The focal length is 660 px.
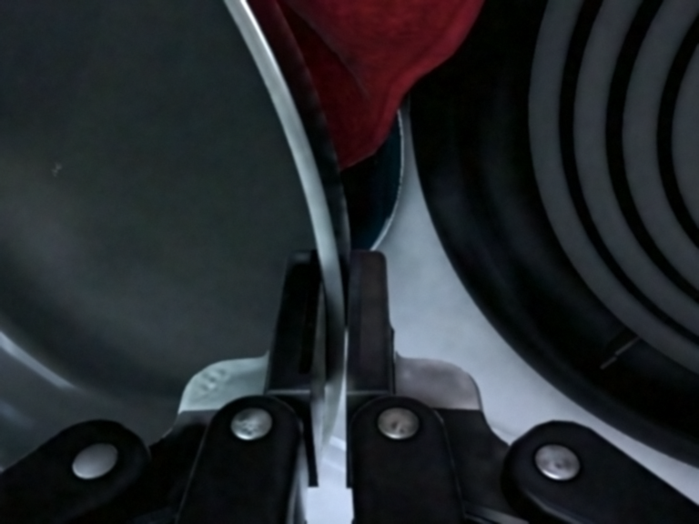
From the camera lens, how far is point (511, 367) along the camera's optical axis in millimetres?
246

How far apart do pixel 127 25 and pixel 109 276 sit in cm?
7.4

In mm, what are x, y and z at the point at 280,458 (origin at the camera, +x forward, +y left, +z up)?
(76, 8, -23)

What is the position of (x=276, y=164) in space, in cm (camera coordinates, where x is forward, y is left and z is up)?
(14.3, 1.6, 2.1)

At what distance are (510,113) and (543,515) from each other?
0.153 meters

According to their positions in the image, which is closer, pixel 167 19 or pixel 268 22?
pixel 268 22

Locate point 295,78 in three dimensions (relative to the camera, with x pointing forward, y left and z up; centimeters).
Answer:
(10.4, 0.9, 2.9)

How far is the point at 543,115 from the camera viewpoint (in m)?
0.182

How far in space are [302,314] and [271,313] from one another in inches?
2.60

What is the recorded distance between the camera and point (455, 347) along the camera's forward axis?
0.829ft

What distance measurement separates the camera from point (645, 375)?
23.1cm

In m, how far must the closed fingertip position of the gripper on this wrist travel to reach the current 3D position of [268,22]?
0.050

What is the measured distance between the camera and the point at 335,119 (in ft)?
0.646

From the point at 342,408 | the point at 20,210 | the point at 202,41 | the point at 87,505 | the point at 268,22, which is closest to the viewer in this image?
the point at 87,505

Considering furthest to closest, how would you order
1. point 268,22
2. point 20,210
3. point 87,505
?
point 20,210 > point 268,22 > point 87,505

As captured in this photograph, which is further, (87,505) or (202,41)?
(202,41)

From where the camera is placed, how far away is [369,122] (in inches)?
7.37

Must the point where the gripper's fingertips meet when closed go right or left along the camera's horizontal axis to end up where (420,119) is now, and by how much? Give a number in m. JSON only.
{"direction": "right", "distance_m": 0.025}

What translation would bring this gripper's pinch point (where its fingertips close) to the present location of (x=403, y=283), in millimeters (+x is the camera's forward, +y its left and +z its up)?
(122, -23, -2)

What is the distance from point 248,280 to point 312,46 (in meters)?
0.078

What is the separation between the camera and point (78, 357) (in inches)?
8.57

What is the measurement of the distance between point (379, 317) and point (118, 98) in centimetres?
9.2

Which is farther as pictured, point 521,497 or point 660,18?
point 660,18

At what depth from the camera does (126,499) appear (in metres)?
0.074

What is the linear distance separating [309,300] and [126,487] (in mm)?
40

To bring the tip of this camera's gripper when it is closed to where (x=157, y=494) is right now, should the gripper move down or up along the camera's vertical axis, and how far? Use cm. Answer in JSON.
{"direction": "down", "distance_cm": 2.2}

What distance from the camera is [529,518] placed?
0.243 feet
